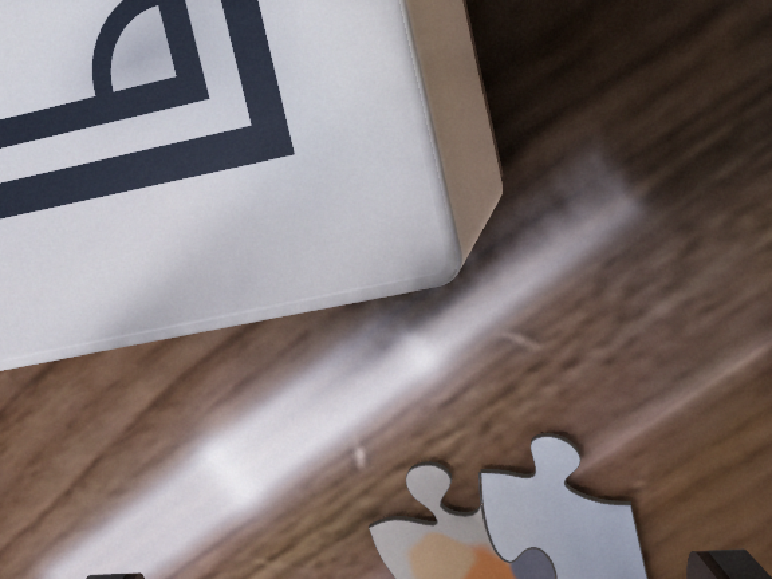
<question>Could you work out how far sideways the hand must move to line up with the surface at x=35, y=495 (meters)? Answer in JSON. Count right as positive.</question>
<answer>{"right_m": -0.080}</answer>
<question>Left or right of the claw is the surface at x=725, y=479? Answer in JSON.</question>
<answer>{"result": "right"}</answer>
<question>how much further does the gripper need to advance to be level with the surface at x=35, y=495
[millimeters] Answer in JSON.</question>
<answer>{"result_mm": 82}</answer>
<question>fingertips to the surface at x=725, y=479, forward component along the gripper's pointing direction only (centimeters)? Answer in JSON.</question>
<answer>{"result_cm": 5.5}</answer>
